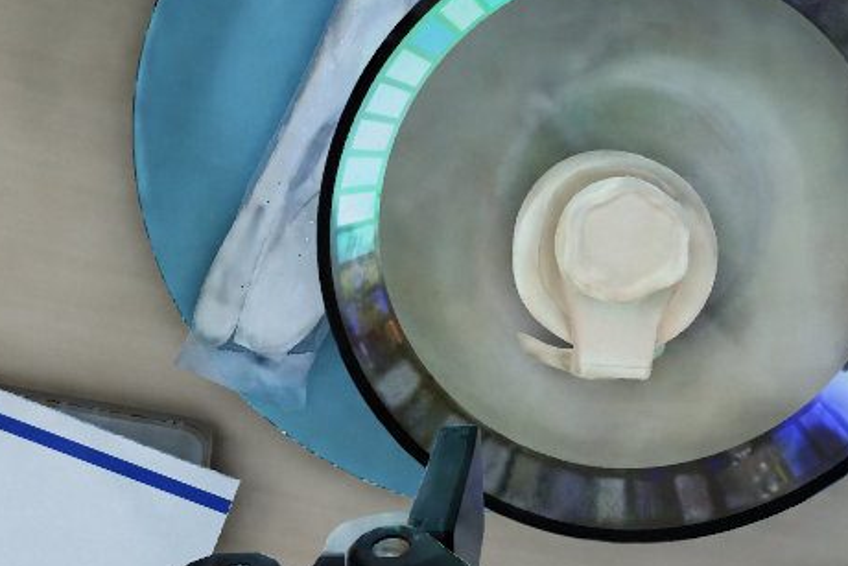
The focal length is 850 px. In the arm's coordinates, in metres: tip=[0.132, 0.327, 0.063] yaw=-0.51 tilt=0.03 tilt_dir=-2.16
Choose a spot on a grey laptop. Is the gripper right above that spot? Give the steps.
Grey laptop: pixel (157, 430)
Going straight down, the gripper lands at: (627, 293)
Offset right in the image: about -0.179 m
Offset up in the image: about -0.068 m
Image right, in the arm's axes = (cos(yaw), sin(yaw)) = (cos(-0.51), sin(-0.51)) = (0.873, -0.488)
Image up, in the arm's axes = (-sin(yaw), cos(yaw)) = (0.488, 0.873)
Move = offset right * image right + offset up * image up = -0.179 * (0.873, -0.488) + (-0.068) * (0.488, 0.873) = (-0.189, 0.028) m
Goal = tip + move = (0.132, 0.327) + (-0.189, 0.028) = (-0.057, 0.355) m
Distance to move = sqrt((-0.189)^2 + 0.028^2) = 0.191 m
Lined up (within 0.02 m)? 0.191 >= 0.02, so no
